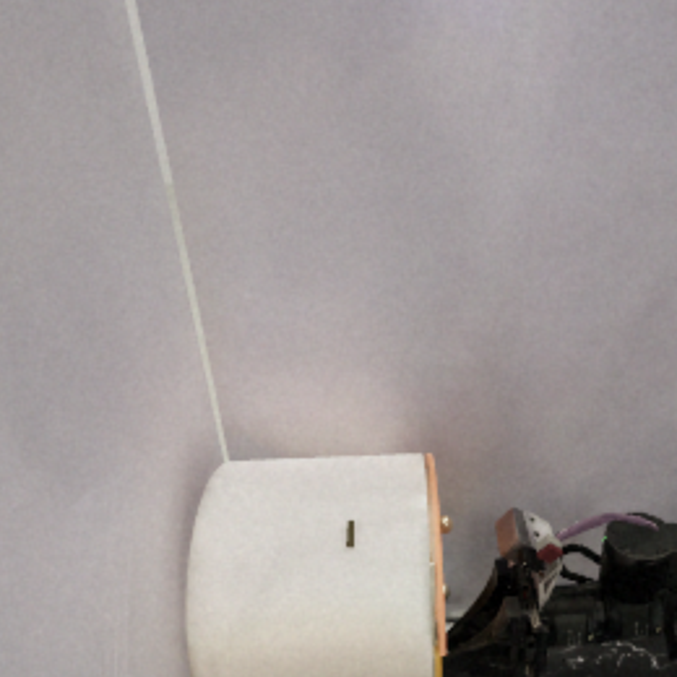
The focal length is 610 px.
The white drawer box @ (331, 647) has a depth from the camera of 15 inches.
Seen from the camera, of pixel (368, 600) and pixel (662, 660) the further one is pixel (662, 660).
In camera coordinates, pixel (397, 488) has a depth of 17 inches.
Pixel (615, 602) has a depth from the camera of 18 inches.
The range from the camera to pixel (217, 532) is 16 inches.
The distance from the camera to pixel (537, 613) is 17 inches.
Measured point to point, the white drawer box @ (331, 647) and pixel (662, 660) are 16 inches apart.
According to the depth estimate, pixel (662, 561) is 16 inches from the camera.
